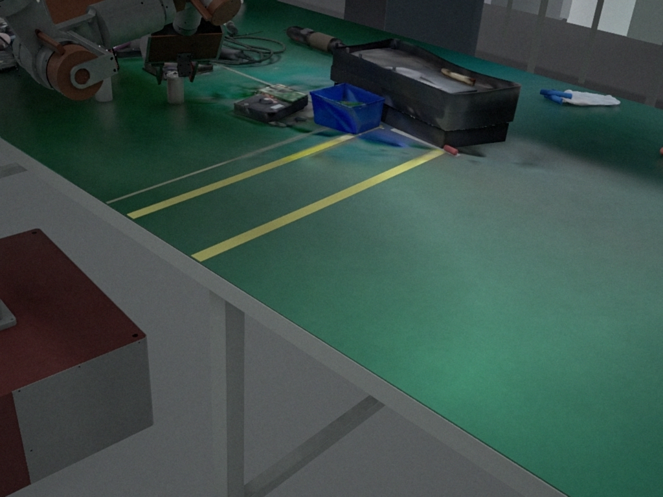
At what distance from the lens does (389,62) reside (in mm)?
1592

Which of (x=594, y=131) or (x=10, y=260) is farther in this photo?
(x=10, y=260)

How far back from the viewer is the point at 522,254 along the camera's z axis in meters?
1.13

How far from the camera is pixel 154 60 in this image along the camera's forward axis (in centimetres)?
146.1

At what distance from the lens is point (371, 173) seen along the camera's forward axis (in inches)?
53.12

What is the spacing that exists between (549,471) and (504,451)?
0.05m

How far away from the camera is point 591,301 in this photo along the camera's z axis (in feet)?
3.37

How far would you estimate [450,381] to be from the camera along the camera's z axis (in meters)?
0.86

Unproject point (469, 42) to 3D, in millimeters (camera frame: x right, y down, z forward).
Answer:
(486, -725, 2597)

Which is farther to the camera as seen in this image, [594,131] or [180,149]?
[594,131]

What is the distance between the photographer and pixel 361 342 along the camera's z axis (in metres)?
0.92

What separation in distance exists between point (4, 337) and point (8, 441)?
0.22 metres

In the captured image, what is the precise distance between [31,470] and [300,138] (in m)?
0.87

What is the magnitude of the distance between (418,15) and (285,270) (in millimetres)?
1915

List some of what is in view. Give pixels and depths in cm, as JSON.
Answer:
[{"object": "cylinder", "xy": [171, 77], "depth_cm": 156.0}, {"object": "black tray", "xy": [336, 75], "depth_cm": 162.6}, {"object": "blue plastic bin", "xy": [326, 116], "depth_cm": 151.4}, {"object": "hard drive", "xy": [274, 100], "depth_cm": 157.3}]

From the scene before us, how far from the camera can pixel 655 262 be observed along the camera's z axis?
113.4cm

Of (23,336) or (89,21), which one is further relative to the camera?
(23,336)

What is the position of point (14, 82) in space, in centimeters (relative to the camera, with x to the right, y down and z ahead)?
(-70.4, -36.9, 164.2)
